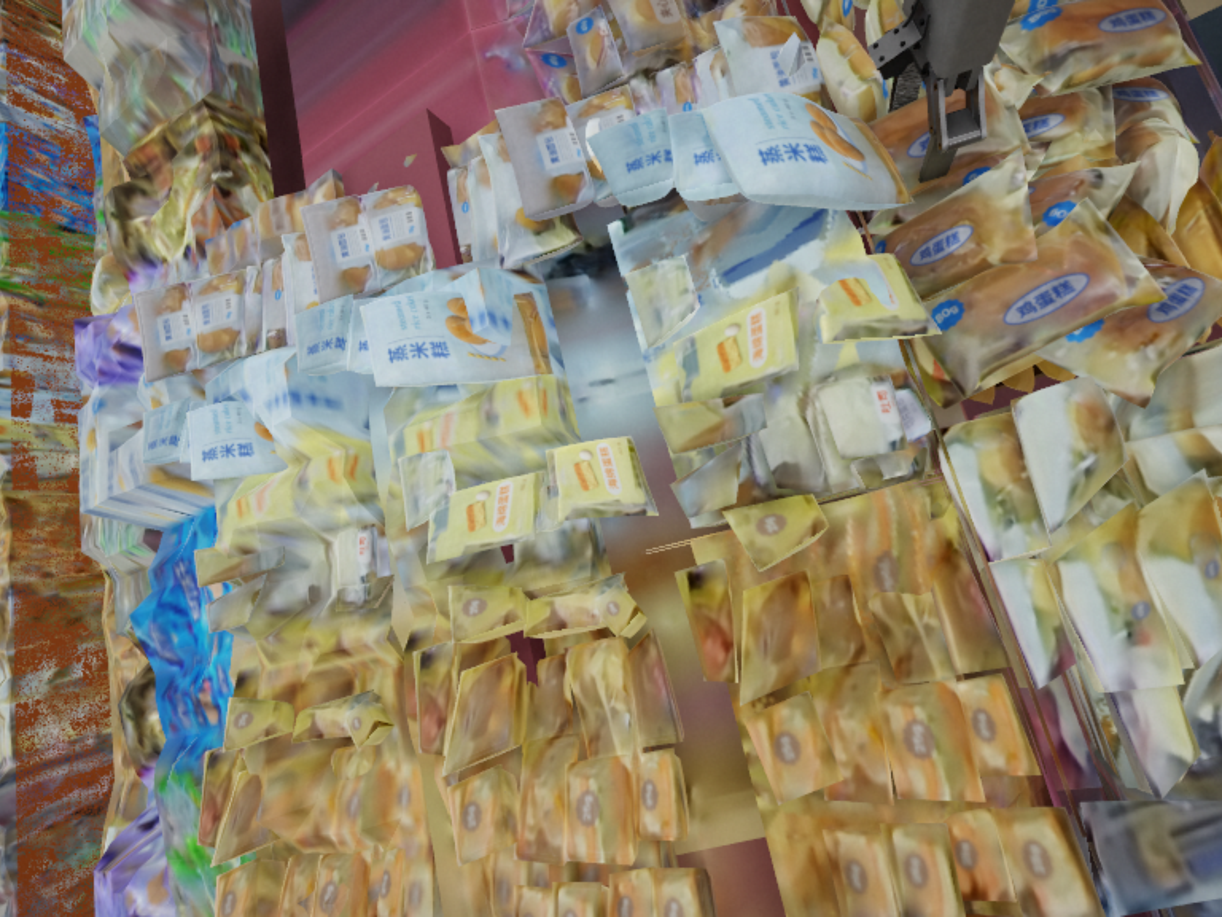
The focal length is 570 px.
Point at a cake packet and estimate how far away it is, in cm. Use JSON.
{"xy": [1092, 441], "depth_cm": 44.9}
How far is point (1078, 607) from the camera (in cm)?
46.1
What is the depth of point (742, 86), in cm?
55.5
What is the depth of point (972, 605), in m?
0.468
